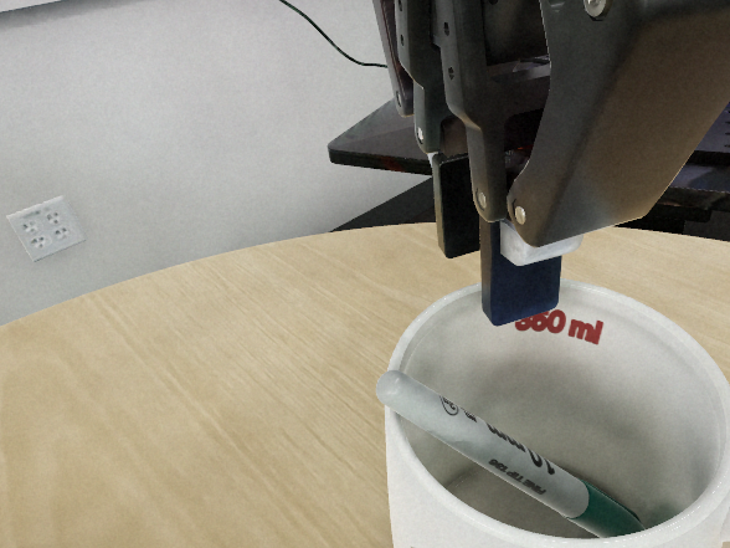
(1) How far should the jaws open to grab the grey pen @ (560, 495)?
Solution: The true width of the grey pen @ (560, 495) is 1.0 cm.
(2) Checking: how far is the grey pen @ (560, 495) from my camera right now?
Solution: The distance from the camera to the grey pen @ (560, 495) comes out to 15.6 cm.
